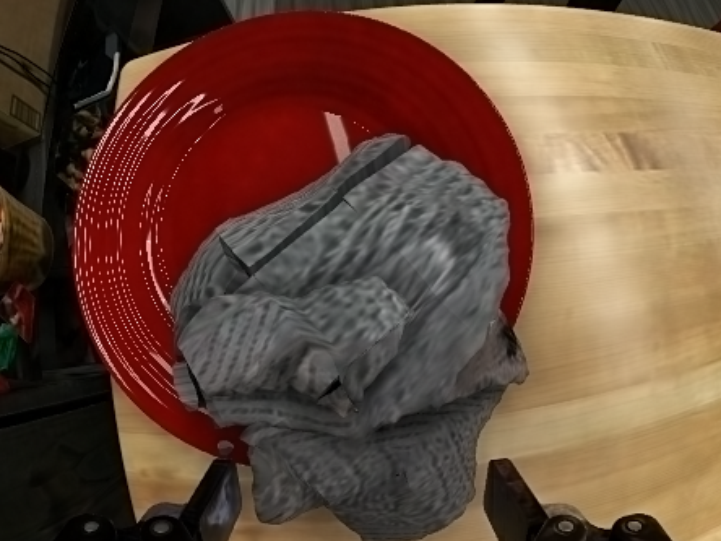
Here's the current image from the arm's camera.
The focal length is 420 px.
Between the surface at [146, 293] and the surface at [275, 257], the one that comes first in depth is the surface at [275, 257].
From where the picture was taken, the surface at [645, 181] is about 218 mm away.
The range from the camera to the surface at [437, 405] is 134 mm.
